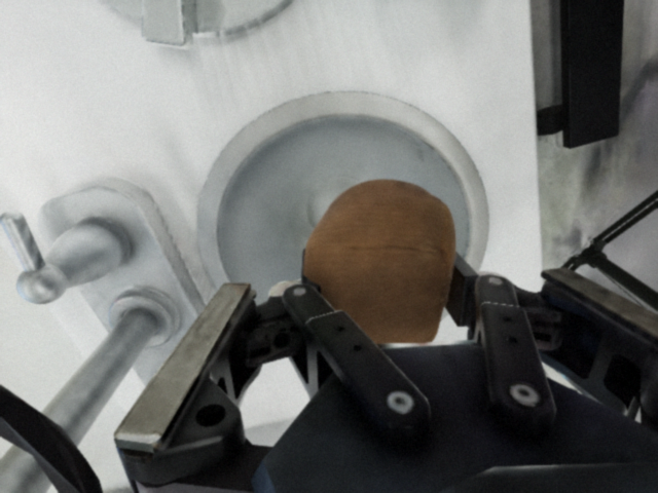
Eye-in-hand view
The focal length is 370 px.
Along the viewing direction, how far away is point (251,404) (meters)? about 0.269 m
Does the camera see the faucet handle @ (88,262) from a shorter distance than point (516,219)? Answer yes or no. yes
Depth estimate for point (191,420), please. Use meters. about 0.075 m
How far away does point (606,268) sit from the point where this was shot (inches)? about 24.3 in
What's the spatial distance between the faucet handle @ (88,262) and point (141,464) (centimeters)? about 13.1 cm
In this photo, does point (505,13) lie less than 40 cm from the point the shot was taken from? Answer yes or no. yes
